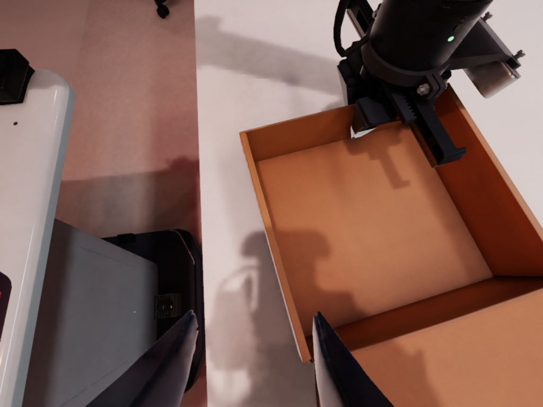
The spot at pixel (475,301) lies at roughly 18.8 cm from the camera.
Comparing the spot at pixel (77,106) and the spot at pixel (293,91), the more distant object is the spot at pixel (77,106).
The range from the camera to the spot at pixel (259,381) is 21.3 cm.
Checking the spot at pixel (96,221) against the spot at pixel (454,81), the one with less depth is the spot at pixel (454,81).
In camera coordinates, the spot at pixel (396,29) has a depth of 15.2 cm.
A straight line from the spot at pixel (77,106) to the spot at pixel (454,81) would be 158.9 cm long.
